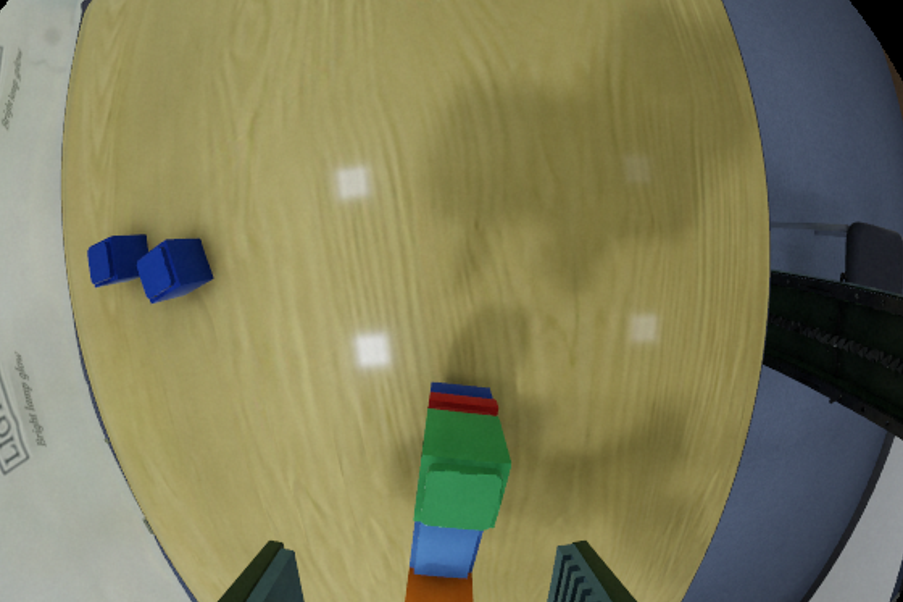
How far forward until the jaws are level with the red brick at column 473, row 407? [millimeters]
~97 millimeters
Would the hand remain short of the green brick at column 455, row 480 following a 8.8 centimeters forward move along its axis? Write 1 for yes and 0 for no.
0
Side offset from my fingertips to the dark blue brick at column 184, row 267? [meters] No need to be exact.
0.16 meters left
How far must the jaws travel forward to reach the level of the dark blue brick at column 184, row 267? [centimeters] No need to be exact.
~14 centimeters
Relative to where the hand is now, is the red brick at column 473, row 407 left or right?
Right
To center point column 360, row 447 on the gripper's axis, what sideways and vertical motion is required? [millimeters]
49 millimeters left; 28 millimeters down
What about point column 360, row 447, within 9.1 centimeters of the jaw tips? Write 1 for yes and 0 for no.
0
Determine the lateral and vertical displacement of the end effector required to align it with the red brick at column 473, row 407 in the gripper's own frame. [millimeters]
20 millimeters right; 22 millimeters up
